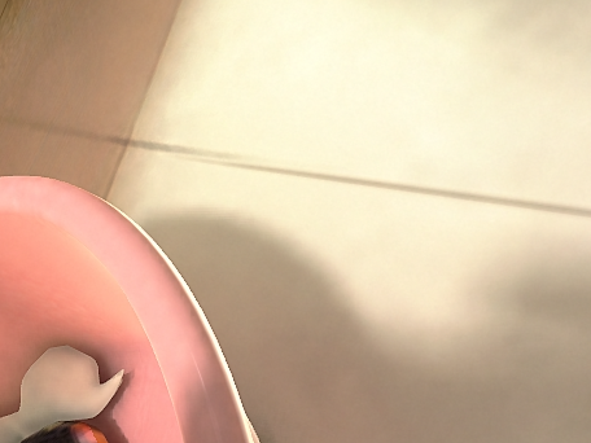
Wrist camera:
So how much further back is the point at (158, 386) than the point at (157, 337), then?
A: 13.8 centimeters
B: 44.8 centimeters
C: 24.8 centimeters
A: 13.8 centimeters
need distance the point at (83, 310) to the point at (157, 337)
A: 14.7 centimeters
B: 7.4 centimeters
A: 14.7 centimeters
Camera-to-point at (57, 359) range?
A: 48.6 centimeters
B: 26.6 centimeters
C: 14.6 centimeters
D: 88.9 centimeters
B: 26.6 centimeters
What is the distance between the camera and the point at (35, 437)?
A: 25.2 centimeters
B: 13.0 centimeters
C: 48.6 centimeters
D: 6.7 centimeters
A: 25.2 centimeters
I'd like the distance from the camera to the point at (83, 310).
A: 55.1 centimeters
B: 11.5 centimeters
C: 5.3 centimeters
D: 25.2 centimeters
D: 25.2 centimeters
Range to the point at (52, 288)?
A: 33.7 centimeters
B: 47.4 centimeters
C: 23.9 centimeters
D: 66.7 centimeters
C: 23.9 centimeters
